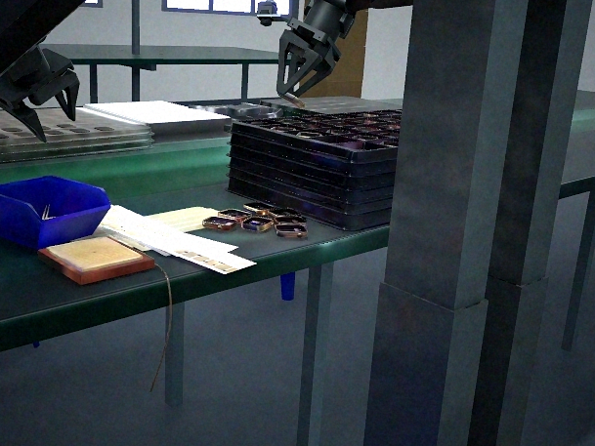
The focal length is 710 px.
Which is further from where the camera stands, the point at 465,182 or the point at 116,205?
the point at 116,205

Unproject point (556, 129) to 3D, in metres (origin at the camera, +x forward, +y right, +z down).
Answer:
(0.575, 0.209, -0.076)

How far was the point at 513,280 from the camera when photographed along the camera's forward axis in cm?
60.6

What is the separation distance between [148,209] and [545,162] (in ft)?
2.212

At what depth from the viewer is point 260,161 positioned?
3.816 ft

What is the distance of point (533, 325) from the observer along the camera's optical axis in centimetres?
63.2

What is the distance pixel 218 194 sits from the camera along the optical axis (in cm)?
120.6

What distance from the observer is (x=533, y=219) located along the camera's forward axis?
1.928 ft

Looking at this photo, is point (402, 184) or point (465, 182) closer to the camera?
point (465, 182)

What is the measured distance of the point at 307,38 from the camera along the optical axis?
1.075 meters

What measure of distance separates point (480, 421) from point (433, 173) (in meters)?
0.256

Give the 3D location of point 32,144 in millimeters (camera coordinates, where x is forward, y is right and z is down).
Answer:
(1354, -507, -150)

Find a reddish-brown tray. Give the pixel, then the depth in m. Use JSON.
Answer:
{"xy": [47, 259], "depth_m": 0.835}

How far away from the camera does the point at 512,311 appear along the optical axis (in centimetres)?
60.8

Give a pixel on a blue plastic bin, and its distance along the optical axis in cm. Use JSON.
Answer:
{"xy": [21, 205], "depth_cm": 85.9}

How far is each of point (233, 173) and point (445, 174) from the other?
2.399 feet

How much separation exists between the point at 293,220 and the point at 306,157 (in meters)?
0.100

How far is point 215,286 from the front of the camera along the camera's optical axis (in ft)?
2.860

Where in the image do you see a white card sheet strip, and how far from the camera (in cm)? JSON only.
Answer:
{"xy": [195, 253], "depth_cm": 89.4}

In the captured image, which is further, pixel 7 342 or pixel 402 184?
pixel 7 342
